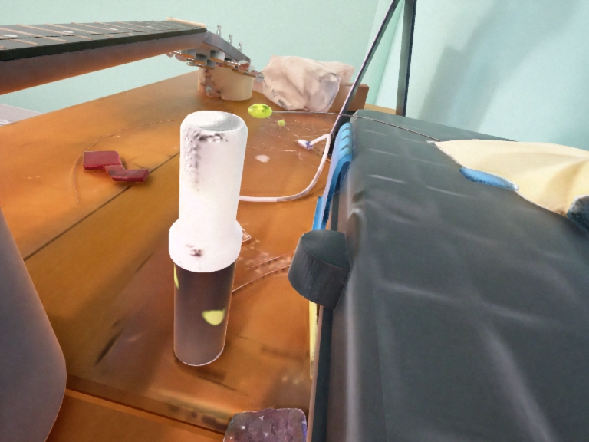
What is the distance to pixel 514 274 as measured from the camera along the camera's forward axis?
0.065m

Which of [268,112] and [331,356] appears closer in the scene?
[331,356]

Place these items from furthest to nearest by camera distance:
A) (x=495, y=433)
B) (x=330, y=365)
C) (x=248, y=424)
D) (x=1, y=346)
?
(x=248, y=424) > (x=1, y=346) > (x=330, y=365) > (x=495, y=433)

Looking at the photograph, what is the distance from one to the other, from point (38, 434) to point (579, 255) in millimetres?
167

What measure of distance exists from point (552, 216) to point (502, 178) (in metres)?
0.022

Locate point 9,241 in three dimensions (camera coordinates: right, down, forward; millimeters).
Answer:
(-81, 6, 89)

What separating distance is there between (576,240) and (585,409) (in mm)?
58

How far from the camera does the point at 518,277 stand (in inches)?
2.54

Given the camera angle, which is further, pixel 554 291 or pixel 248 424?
pixel 248 424

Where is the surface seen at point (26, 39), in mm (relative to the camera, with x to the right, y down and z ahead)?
(-145, -98, 170)

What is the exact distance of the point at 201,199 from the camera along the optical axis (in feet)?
0.308

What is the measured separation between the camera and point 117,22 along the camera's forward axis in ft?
0.911

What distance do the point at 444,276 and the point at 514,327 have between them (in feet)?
0.043

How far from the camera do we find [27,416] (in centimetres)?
9.6

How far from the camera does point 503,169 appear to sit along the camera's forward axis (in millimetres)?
113

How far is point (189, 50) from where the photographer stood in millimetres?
403

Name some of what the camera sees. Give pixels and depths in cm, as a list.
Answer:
- acoustic guitar [81,57]: 19.1 cm
- yellow cloth [554,166]: 10.3 cm
- desk calendar [411,24]: 29.4 cm
- beige cloth [284,86]: 53.1 cm
- red tag [114,171]: 26.2 cm
- white usb cable [307,143]: 38.4 cm

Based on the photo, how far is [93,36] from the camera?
207mm
